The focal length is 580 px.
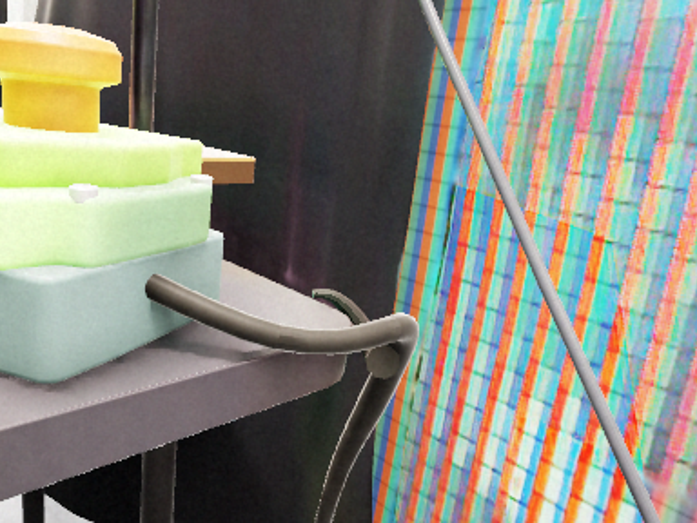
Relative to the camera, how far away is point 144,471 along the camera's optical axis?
27.32 inches

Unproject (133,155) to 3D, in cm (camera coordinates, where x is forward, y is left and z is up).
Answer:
(15.8, 6.0, 2.9)

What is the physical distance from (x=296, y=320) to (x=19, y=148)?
0.108 meters

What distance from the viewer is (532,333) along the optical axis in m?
0.706

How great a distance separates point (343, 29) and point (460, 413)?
511mm

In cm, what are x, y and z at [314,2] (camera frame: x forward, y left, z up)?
(72.9, 4.3, 32.4)

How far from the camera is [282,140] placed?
2.588ft

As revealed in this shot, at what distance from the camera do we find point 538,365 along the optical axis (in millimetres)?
704

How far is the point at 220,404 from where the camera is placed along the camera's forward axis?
0.559 feet

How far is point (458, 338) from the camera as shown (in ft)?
2.536

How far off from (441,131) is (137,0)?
403mm

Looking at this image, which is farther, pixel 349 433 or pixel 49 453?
pixel 349 433

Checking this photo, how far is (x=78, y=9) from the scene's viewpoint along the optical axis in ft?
3.211

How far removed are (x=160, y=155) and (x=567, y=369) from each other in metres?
0.617

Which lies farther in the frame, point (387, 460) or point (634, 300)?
point (387, 460)

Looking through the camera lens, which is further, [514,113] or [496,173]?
[514,113]

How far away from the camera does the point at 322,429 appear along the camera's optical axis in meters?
0.845
